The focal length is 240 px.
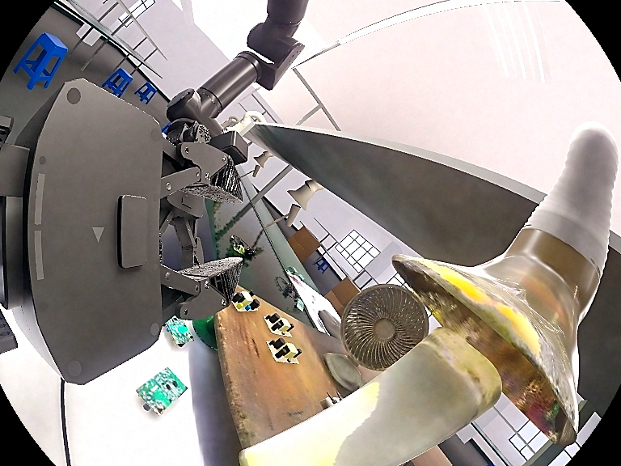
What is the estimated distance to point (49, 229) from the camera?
3.0 cm

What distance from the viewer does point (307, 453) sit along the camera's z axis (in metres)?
0.09

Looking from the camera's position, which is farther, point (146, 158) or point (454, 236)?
point (454, 236)

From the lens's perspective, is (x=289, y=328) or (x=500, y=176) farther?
(x=289, y=328)

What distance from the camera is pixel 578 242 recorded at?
0.306 feet

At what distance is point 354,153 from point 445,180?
29.5 cm

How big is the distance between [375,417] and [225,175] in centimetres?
17.0

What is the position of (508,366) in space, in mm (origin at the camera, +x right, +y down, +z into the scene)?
(188, 126, 145)

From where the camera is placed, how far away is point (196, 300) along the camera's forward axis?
0.11m

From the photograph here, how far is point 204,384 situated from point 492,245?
48.5 cm

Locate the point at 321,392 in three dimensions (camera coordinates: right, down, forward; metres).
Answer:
(0.016, 0.232, 0.292)

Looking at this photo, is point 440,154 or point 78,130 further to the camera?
point 440,154

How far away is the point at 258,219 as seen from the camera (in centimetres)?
157.8

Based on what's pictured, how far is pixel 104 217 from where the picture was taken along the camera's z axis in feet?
0.16

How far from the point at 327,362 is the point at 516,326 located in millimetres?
381

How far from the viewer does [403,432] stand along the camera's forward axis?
0.265 feet

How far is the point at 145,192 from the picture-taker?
64 mm
